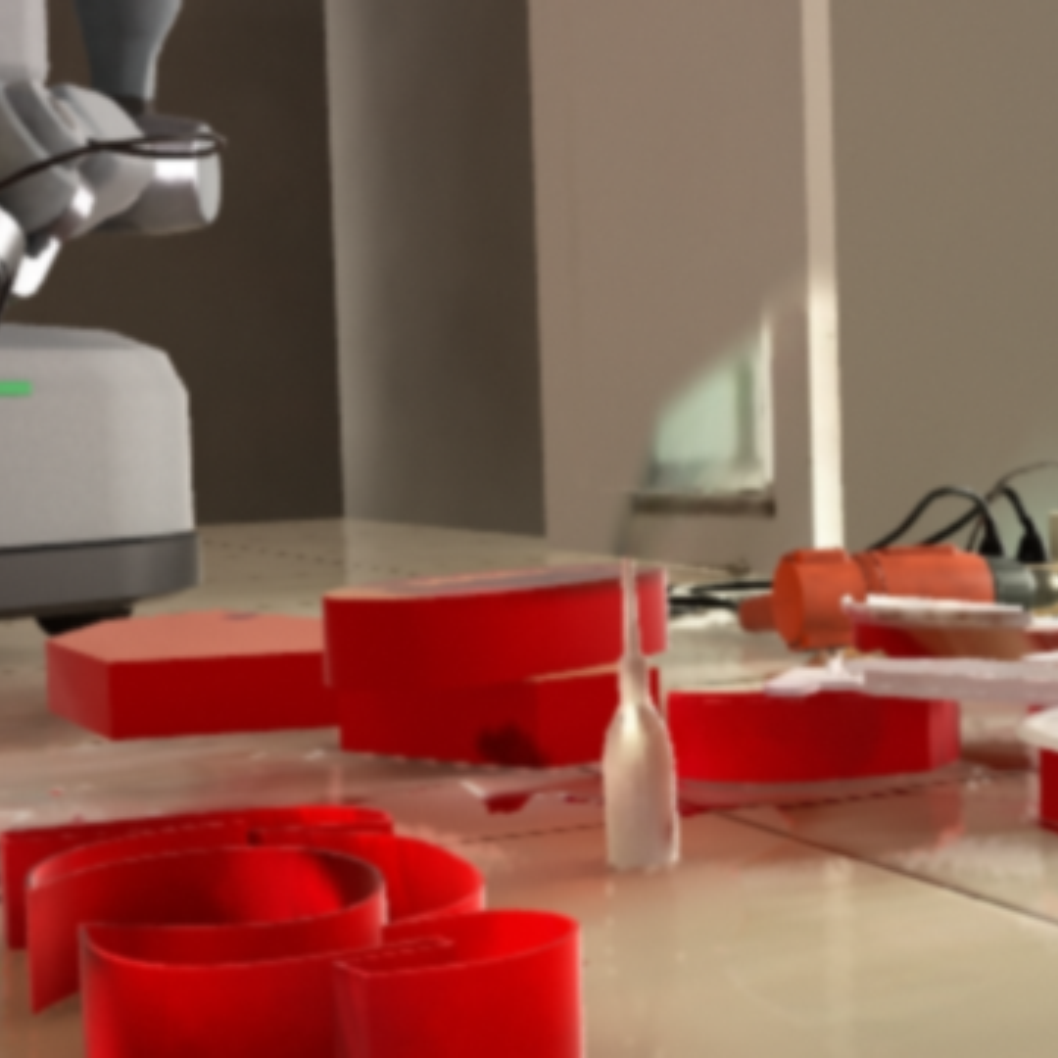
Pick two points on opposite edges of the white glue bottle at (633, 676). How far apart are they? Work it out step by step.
Actual size ≈ 12.4 cm
Edges: (627, 558), (644, 866)
Apparent size = sqrt((644 - 627)^2 + (866 - 558)^2) = 308 px
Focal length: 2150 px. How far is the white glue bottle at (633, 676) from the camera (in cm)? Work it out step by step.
Depth = focal length * actual size / apparent size = 2150 * 12.4 / 308 = 86.6 cm
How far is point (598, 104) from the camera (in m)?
2.675
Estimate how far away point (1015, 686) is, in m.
1.017
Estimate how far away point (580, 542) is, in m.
2.757
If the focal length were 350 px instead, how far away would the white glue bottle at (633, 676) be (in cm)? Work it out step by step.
Depth = focal length * actual size / apparent size = 350 * 12.4 / 308 = 14.1 cm
